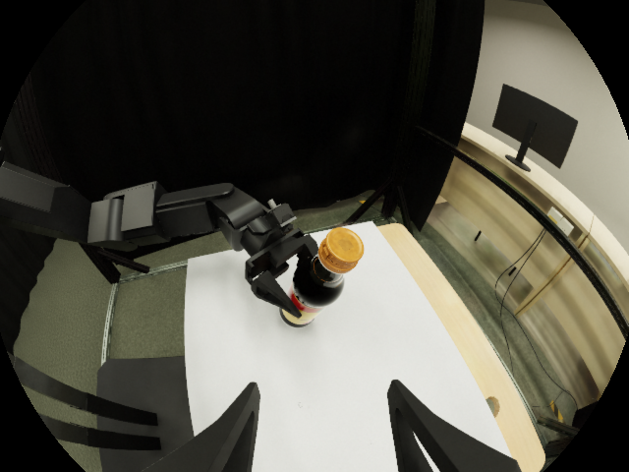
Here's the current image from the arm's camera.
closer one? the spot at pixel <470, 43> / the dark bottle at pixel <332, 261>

the dark bottle at pixel <332, 261>

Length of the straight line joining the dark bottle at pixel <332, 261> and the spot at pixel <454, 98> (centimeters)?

126 cm

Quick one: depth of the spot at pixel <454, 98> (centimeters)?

90 cm

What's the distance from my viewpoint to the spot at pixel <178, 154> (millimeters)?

1017 mm

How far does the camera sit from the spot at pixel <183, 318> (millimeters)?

1032 mm

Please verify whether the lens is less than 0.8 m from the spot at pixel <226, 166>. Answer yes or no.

no

